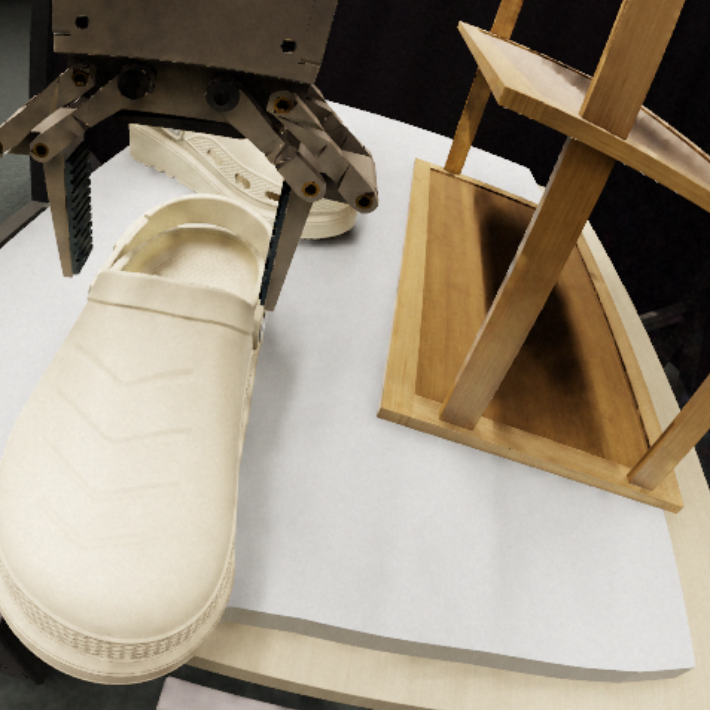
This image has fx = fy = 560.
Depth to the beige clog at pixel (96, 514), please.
0.159m.
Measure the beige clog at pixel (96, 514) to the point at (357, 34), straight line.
1.547m.
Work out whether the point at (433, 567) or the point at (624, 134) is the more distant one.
The point at (433, 567).
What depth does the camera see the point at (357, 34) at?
1.379m.
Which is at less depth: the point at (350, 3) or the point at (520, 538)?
The point at (520, 538).
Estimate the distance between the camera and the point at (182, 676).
0.700m.
